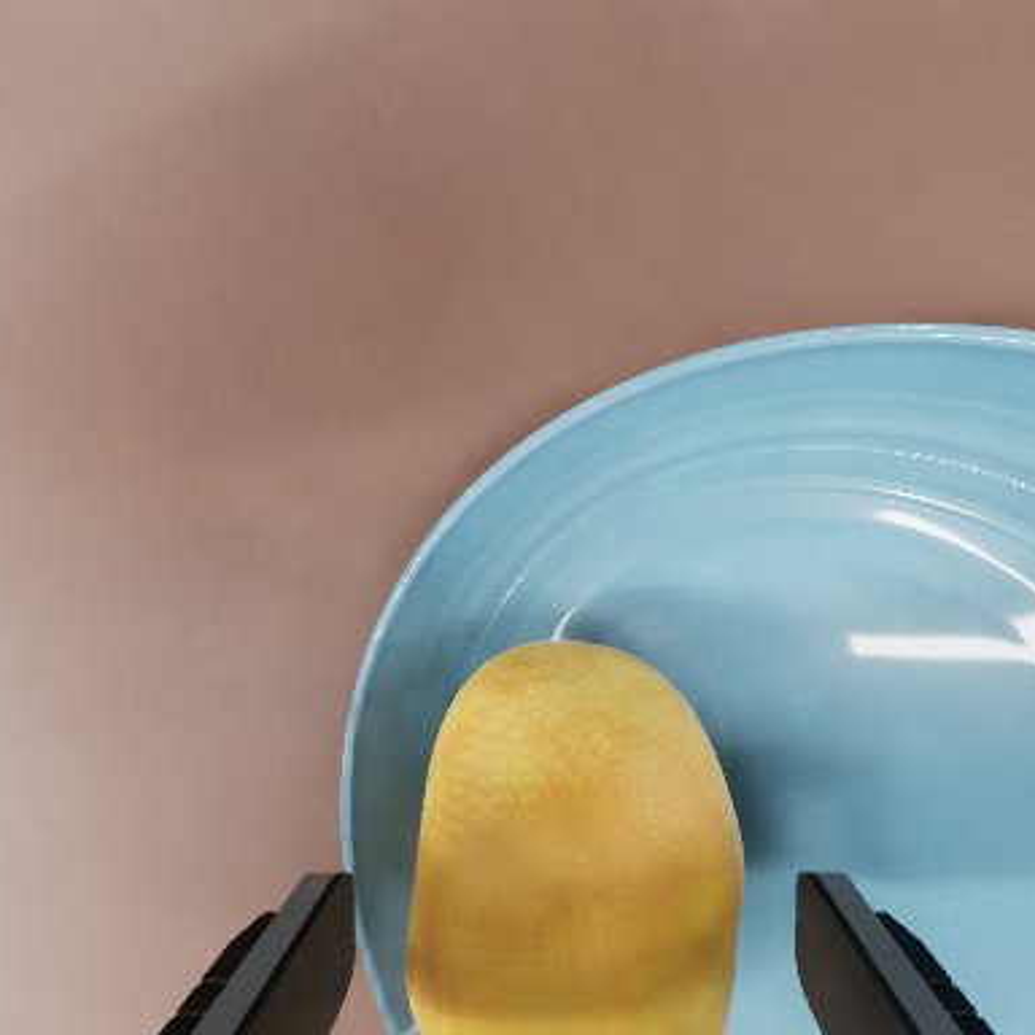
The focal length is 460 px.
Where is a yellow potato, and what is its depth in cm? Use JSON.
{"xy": [626, 826], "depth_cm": 6.6}
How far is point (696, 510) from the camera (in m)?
0.10
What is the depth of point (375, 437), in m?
0.13
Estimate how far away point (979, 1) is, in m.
0.09
